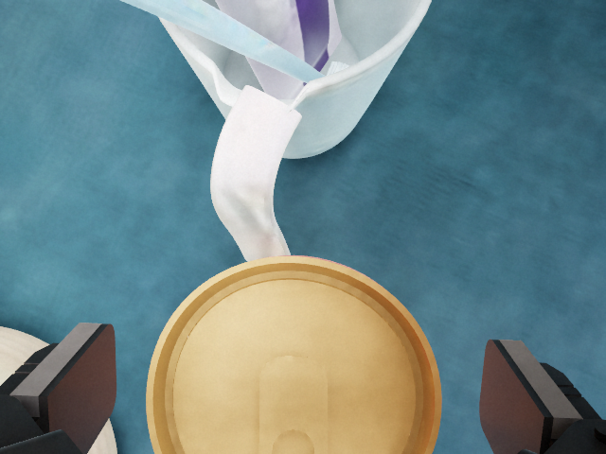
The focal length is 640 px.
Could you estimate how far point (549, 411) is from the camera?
111 mm

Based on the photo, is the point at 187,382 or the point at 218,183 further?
the point at 218,183

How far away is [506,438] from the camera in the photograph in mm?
129

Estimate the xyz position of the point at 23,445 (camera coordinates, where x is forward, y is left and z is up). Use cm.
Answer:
(8.5, 3.7, -2.9)

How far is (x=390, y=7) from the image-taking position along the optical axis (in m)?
0.217

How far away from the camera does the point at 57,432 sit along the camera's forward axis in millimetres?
88

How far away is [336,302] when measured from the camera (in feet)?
0.417

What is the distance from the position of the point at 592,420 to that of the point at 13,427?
0.093m

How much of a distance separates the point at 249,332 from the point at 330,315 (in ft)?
0.054

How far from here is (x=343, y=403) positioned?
4.91 inches

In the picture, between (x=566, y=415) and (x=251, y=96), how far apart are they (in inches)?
4.11

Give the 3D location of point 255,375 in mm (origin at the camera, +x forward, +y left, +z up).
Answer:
(125, 9, -29)

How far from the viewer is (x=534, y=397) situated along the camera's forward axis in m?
0.116

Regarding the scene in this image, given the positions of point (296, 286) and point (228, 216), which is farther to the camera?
point (228, 216)

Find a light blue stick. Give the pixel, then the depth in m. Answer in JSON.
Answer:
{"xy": [247, 41], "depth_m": 0.172}

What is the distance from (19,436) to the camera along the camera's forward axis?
96mm

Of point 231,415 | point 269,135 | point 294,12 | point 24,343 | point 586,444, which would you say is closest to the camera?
point 586,444

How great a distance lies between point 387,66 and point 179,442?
0.375 ft
